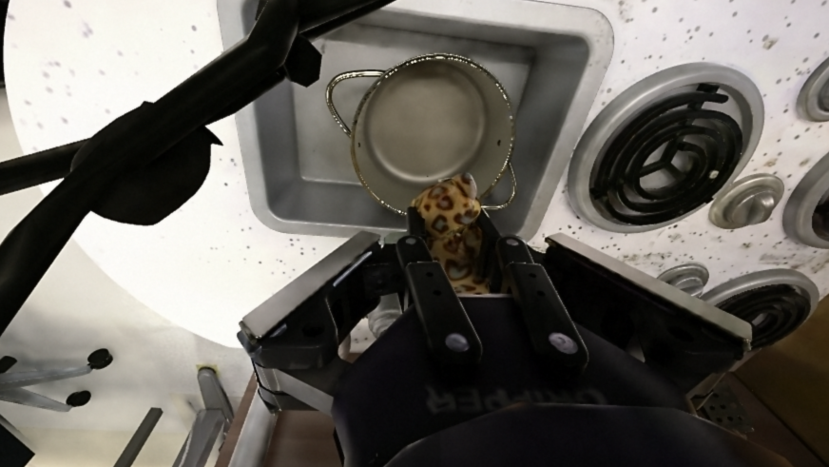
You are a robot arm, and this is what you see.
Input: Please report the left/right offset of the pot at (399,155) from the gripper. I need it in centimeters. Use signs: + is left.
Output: 2.2
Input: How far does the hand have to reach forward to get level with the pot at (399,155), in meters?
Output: 0.151
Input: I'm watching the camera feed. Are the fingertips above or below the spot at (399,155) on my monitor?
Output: below
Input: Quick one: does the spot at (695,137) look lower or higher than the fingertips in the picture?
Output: higher
